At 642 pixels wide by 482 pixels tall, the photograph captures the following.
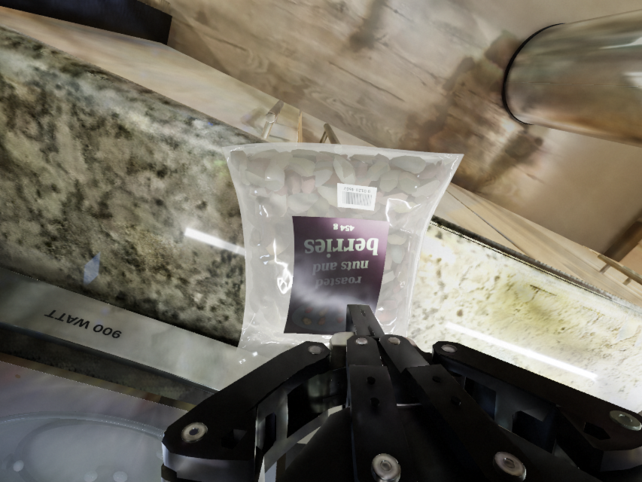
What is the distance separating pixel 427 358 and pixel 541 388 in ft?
0.116

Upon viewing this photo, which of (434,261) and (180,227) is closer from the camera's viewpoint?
(180,227)

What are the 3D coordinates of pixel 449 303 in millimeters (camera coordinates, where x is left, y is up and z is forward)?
(-130, -63, 310)

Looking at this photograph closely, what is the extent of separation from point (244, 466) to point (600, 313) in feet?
1.358

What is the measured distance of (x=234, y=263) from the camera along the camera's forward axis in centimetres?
27.3

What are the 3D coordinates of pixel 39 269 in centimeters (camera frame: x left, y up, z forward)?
(24.2, -2.5, 26.5)

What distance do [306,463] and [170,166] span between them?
222 mm

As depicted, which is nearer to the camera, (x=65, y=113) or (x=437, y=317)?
(x=65, y=113)

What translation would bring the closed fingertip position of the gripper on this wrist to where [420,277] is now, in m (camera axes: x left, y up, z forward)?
(-0.077, 0.008, 0.129)

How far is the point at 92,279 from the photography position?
273 millimetres

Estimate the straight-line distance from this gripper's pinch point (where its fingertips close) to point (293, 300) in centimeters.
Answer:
7.2

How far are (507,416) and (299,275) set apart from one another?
141 mm

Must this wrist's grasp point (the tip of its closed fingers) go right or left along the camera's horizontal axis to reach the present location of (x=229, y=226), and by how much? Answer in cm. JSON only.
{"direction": "left", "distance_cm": 9.5}

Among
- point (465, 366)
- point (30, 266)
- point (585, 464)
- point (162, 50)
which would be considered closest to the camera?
point (585, 464)

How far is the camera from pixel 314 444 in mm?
73

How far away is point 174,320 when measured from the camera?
300mm

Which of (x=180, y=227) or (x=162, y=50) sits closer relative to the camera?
(x=180, y=227)

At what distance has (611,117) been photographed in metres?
0.674

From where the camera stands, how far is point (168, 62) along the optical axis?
1.914ft

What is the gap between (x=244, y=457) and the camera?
67 mm

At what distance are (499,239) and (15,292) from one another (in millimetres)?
604

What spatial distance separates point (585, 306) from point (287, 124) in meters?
0.511

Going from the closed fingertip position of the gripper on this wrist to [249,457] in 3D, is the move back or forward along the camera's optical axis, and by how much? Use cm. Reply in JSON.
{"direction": "back", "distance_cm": 9.6}

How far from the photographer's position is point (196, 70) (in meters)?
0.659

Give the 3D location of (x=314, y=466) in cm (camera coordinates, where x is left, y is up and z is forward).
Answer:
(0.1, -4.9, 6.7)

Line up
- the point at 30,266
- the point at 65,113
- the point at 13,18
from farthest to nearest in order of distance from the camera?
the point at 13,18 > the point at 30,266 > the point at 65,113

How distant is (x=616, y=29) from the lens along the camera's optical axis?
67.3 cm
